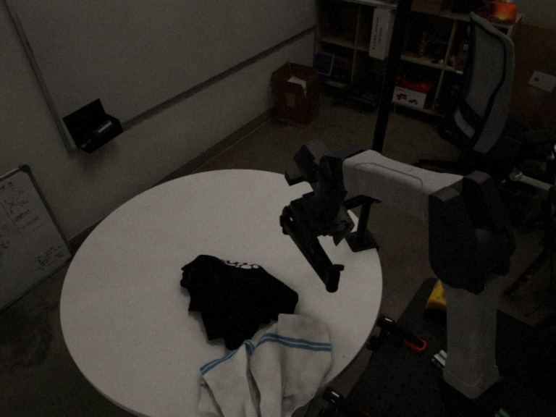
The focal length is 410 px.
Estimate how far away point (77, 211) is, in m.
2.100
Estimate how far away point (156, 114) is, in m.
2.268
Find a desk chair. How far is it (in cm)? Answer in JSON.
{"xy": [476, 139], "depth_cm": 210.2}
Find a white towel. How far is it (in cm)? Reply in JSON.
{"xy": [236, 389], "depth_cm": 86.3}
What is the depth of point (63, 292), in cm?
111.3
